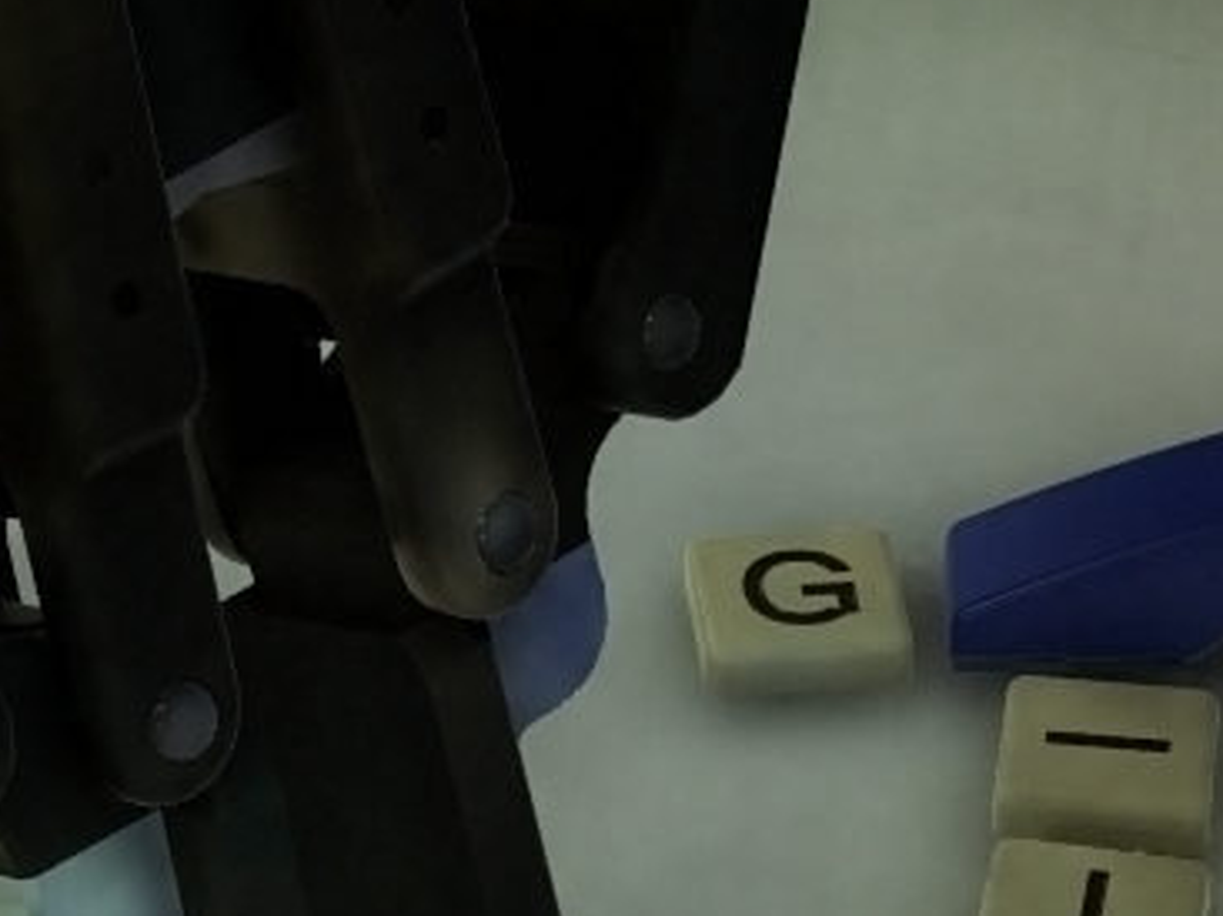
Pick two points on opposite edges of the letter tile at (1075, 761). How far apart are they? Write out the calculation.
Real size ≈ 1.9 cm
Endpoints: (999, 755), (1212, 774)
Size in the image = sqrt((1212 - 999)^2 + (774 - 755)^2) = 214 px
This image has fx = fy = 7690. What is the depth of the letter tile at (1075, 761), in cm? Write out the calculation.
Depth = focal length * real size / size in the image = 7690 * 1.9 / 214 = 68.3 cm
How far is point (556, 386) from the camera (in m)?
0.518
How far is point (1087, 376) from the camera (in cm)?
74.7
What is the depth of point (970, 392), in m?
0.745
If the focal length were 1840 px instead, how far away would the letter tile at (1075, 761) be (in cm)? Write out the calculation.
Depth = focal length * real size / size in the image = 1840 * 1.9 / 214 = 16.3 cm
